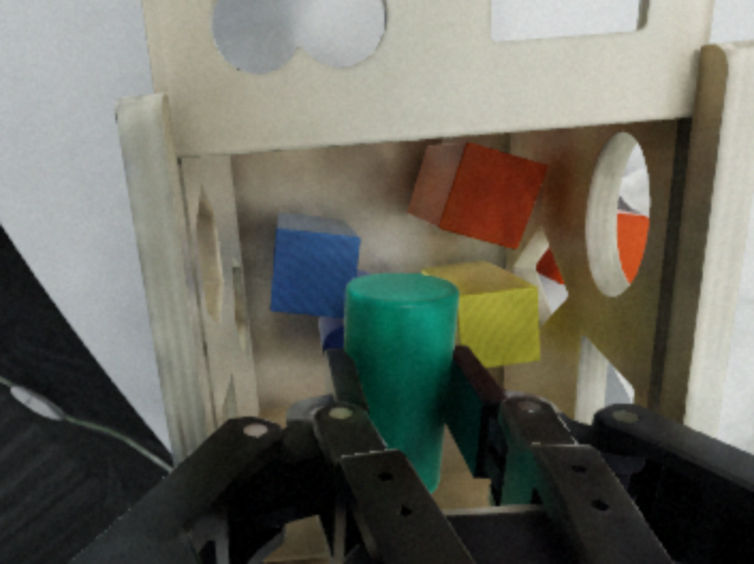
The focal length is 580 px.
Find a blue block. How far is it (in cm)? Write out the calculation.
Location: (306, 257)
Edge pixels: (273, 261), (356, 270)
Size in the image = √((356 − 273)² + (270 − 261)²) = 83 px
True size ≈ 2.9 cm
Depth = focal length × true size / size in the image = 580 × 2.9 / 83 = 20.3 cm
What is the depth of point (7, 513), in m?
1.104
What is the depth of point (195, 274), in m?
0.146
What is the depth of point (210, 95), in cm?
13.0
